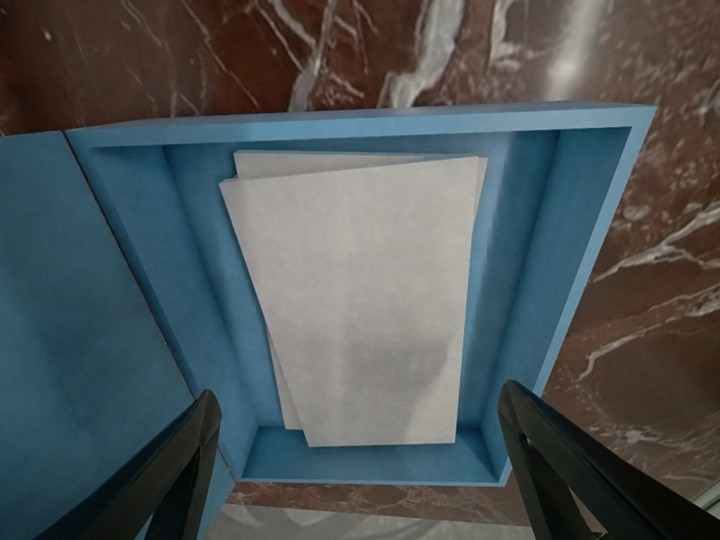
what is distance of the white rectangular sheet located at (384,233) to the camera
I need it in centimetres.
9.8 cm
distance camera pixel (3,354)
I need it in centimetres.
6.8 cm
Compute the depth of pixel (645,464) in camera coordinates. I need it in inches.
7.7 in
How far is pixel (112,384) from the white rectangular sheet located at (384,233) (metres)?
0.094 m
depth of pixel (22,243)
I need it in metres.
0.068 m
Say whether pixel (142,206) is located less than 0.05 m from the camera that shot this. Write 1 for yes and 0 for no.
0
